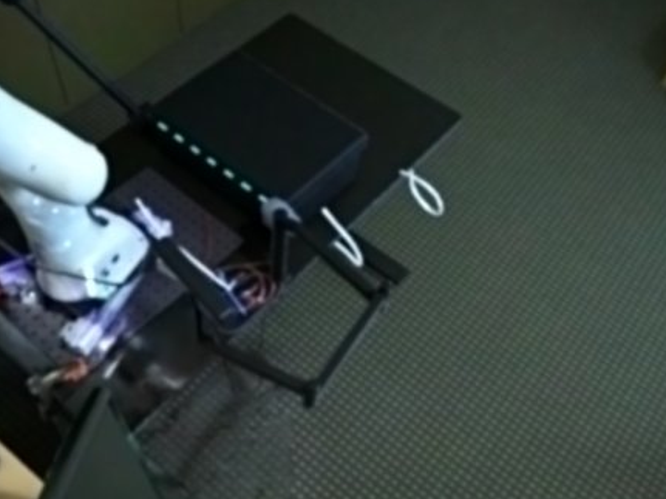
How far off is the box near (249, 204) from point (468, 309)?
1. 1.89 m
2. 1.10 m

2

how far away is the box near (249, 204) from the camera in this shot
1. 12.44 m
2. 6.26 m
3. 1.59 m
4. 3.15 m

3

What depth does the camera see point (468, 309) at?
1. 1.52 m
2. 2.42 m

2

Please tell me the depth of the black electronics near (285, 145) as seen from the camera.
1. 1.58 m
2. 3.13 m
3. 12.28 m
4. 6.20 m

1

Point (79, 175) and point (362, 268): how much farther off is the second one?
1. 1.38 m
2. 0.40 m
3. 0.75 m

1

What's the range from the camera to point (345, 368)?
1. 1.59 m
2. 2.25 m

2

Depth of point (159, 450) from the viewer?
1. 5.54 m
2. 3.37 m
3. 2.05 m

3

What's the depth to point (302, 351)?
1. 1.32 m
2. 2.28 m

2

